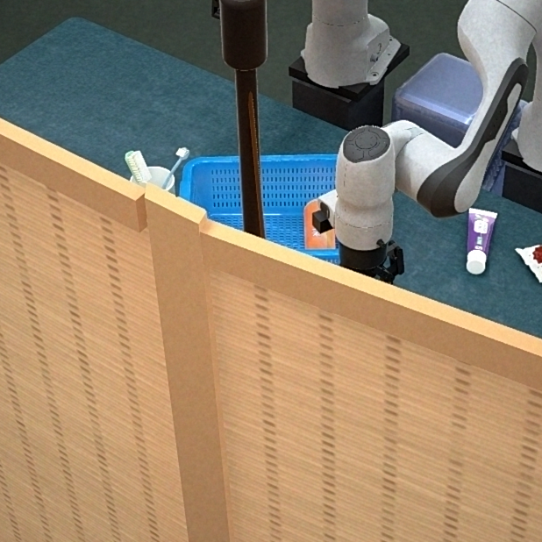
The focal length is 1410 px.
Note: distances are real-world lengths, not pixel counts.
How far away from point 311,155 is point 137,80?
21.42 inches

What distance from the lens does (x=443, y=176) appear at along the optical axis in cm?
203.2

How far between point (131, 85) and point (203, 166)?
1.445 feet

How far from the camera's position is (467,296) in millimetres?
2451

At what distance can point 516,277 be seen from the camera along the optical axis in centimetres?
248.4

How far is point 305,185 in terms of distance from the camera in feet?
8.790

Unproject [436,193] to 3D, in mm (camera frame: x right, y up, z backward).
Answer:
(239, 112, -2038)

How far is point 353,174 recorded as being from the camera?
6.665ft

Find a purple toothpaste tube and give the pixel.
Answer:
(484, 224)

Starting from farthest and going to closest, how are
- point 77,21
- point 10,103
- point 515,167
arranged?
point 77,21, point 10,103, point 515,167

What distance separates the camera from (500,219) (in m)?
2.597

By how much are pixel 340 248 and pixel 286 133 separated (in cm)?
68.2

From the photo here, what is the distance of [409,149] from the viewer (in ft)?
6.810

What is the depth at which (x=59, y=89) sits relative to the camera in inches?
115.02

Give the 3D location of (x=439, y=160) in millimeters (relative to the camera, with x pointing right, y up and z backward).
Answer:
(246, 160, -2049)

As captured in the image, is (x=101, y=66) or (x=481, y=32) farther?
(x=101, y=66)

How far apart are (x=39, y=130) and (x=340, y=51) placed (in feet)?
2.055

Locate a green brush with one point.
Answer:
(135,167)

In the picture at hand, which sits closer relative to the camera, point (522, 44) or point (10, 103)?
point (522, 44)
